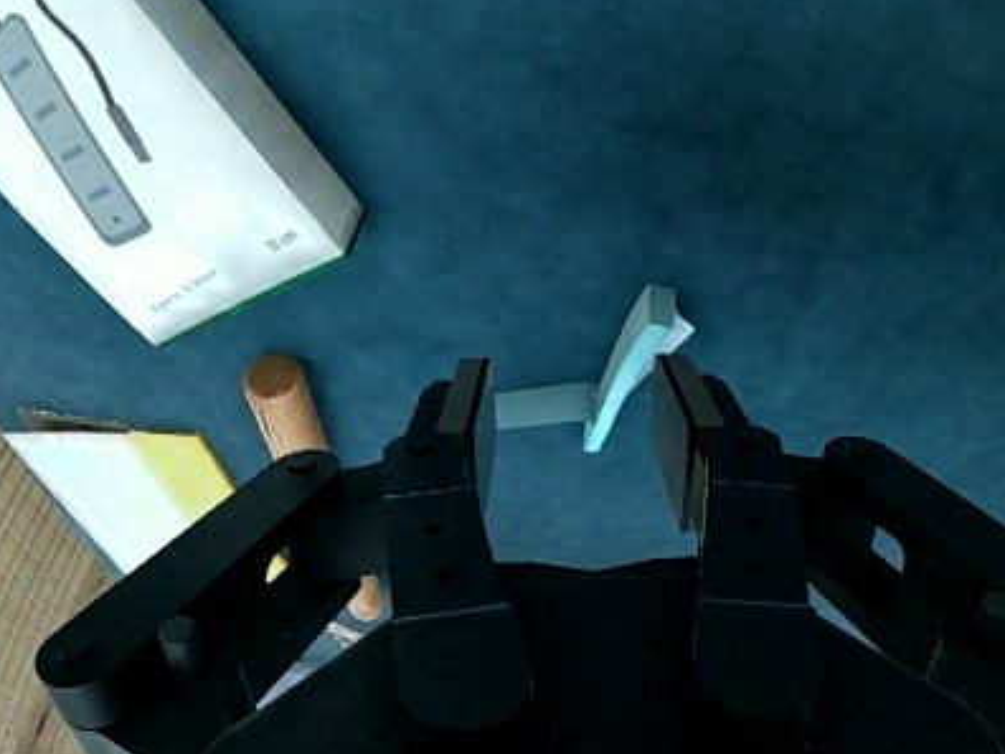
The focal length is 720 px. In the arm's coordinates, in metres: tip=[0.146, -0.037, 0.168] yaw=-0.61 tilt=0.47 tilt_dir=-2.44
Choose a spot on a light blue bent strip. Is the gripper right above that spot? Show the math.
Light blue bent strip: at (508, 417)
Going straight down, the gripper lands at: (599, 178)
Offset right in the picture ≈ -0.031 m
Offset up in the picture ≈ -0.102 m
Picture right, in the arm's axes = (cos(yaw), sin(yaw)) = (cos(-0.61), sin(-0.61)) = (0.820, -0.573)
Picture up, in the arm's axes = (-sin(yaw), cos(yaw)) = (0.573, 0.820)
Move = offset right × picture right + offset up × picture up = -0.031 × (0.820, -0.573) + (-0.102) × (0.573, 0.820) = (-0.084, -0.066) m
Target = tip + move = (0.146, -0.037) + (-0.084, -0.066) = (0.062, -0.103) m
Length of the move = √((-0.084)² + (-0.066)²) = 0.107 m
Lined up (within 0.02 m)? 0.107 ≥ 0.02, so no
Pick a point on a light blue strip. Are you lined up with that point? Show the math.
Light blue strip: at (661, 333)
Going straight down, the gripper lands at: (599, 178)
Offset right in the picture ≈ 0.022 m
Offset up in the picture ≈ -0.044 m
Picture right, in the arm's axes = (cos(yaw), sin(yaw)) = (cos(-0.61), sin(-0.61)) = (0.820, -0.573)
Picture up, in the arm's axes = (-sin(yaw), cos(yaw)) = (0.573, 0.820)
Move = offset right × picture right + offset up × picture up = 0.022 × (0.820, -0.573) + (-0.044) × (0.573, 0.820) = (-0.007, -0.049) m
Target = tip + move = (0.146, -0.037) + (-0.007, -0.049) = (0.139, -0.086) m
Length of the move = √((-0.007)² + (-0.049)²) = 0.049 m
Lined up (within 0.02 m)? 0.049 ≥ 0.02, so no
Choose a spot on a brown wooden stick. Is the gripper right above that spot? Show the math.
Brown wooden stick: at (280, 394)
Going straight down, the gripper lands at: (599, 178)
Offset right in the picture ≈ -0.121 m
Offset up in the picture ≈ -0.091 m
Picture right, in the arm's axes = (cos(yaw), sin(yaw)) = (cos(-0.61), sin(-0.61)) = (0.820, -0.573)
Picture up, in the arm's axes = (-sin(yaw), cos(yaw)) = (0.573, 0.820)
Move = offset right × picture right + offset up × picture up = -0.121 × (0.820, -0.573) + (-0.091) × (0.573, 0.820) = (-0.151, -0.005) m
Target = tip + move = (0.146, -0.037) + (-0.151, -0.005) = (-0.005, -0.042) m
Length of the move = √((-0.151)² + (-0.005)²) = 0.151 m
Lined up (within 0.02 m)? 0.151 ≥ 0.02, so no
